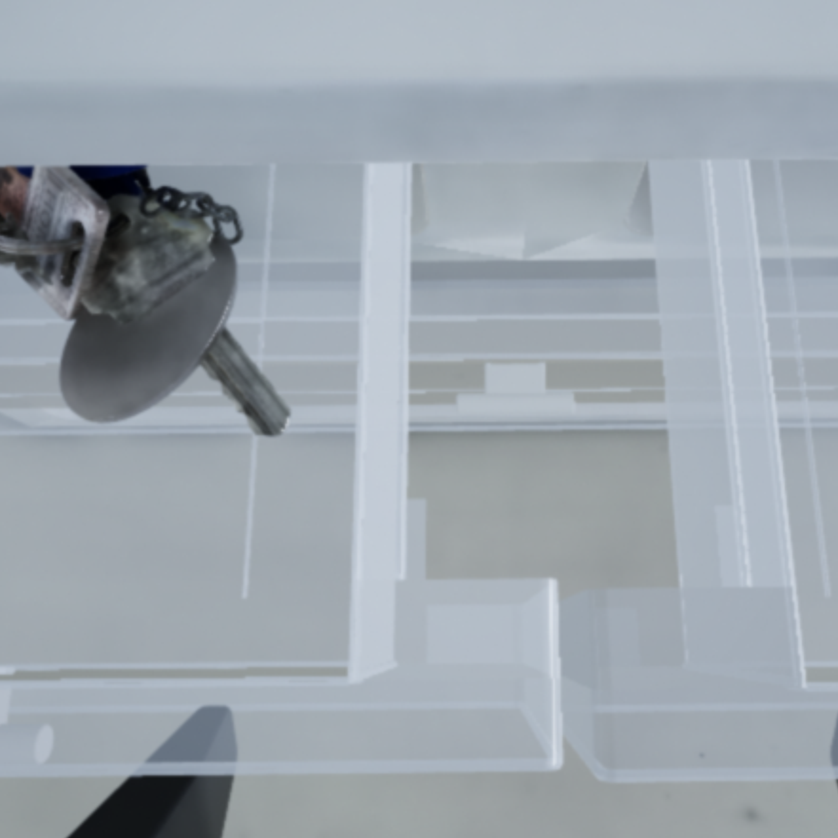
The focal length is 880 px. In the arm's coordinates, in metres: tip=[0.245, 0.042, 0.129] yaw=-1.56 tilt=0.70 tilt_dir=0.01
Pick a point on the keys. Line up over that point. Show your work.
Keys: pixel (122, 285)
Going straight down, the gripper lands at: (500, 679)
Gap right in the picture ≈ -0.073 m
Gap up in the picture ≈ 0.075 m
Picture right, in the arm's axes = (cos(yaw), sin(yaw)) = (cos(-1.56), sin(-1.56)) = (0.011, -1.000)
Picture up, in the arm's axes = (-sin(yaw), cos(yaw)) = (1.000, 0.011)
Move = gap right × picture right + gap up × picture up = -0.073 × (0.011, -1.000) + 0.075 × (1.000, 0.011) = (0.074, 0.074) m
New position = tip + move = (0.245, 0.042) + (0.074, 0.074) = (0.319, 0.116) m
Distance to move = √(0.074² + 0.074²) = 0.105 m
Lined up already (within 0.02 m)? 0.105 ≥ 0.02, so no
